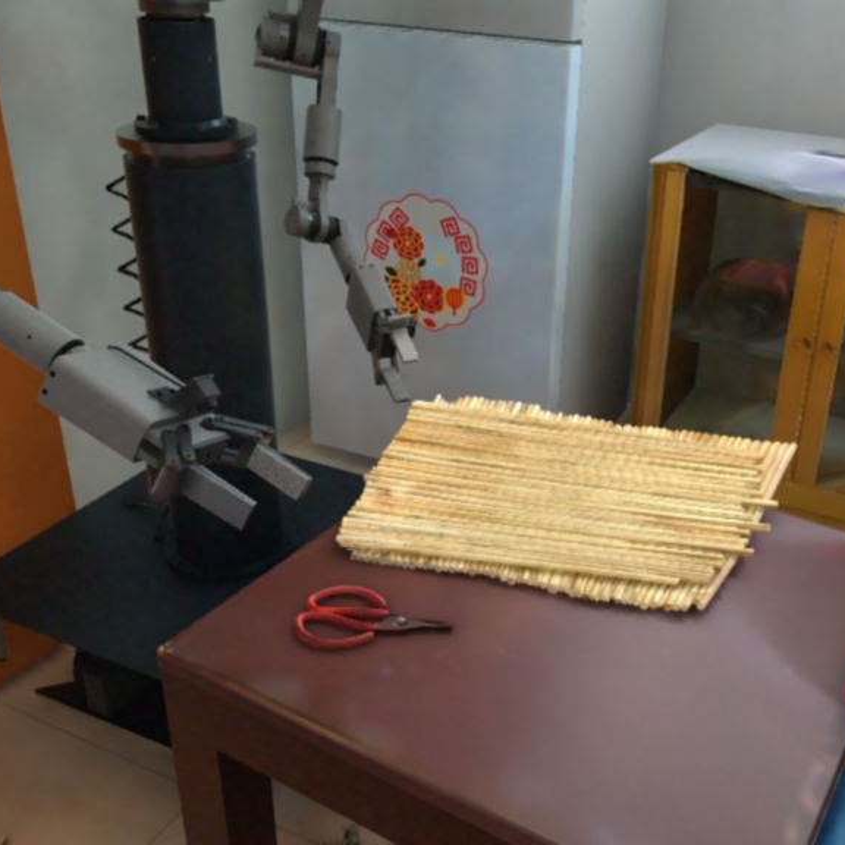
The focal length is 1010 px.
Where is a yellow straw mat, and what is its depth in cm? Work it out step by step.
Pixel: (567, 496)
Edges: (369, 473), (768, 533)
Apparent size = sqrt((768 - 369)^2 + (533 - 473)^2) = 403 px
True size: about 49.1 cm
Depth = focal length * true size / apparent size = 1010 * 49.1 / 403 = 123.1 cm
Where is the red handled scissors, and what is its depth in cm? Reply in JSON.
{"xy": [437, 625], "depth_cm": 102.2}
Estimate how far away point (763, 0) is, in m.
2.06
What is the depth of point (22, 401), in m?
1.45
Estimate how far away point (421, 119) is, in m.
1.81
